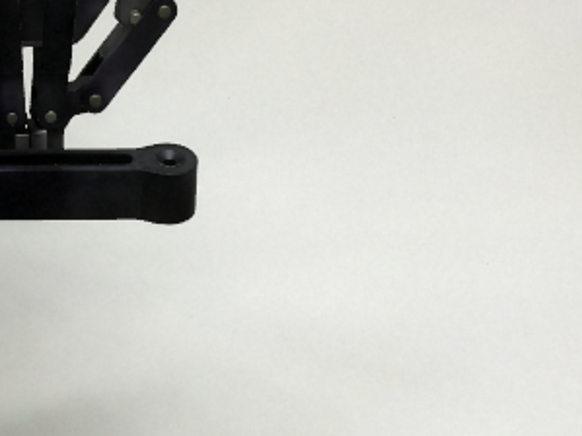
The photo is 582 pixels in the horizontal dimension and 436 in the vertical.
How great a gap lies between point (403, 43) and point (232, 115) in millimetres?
121

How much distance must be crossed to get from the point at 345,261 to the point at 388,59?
20.6 centimetres

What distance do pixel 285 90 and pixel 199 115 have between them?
5.3cm

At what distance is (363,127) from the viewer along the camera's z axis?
287.0cm

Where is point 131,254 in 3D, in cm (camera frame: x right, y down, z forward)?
(-7.7, 1.7, 275.2)

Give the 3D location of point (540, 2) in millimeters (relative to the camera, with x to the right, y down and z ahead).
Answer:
(131, -113, 2994)

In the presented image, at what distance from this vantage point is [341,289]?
2.734m

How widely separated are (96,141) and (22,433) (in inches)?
10.77

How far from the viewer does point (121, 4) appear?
2.347 m

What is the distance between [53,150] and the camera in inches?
92.34

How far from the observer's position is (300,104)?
288.8 centimetres

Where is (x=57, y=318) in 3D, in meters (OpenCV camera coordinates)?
(-0.111, 0.048, 2.698)

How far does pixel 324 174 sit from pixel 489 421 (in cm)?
23.5

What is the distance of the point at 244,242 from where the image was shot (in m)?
2.767

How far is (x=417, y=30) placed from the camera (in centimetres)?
296.1

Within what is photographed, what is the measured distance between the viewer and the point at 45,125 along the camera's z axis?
2.350 meters

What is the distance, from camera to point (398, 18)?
2.971 meters
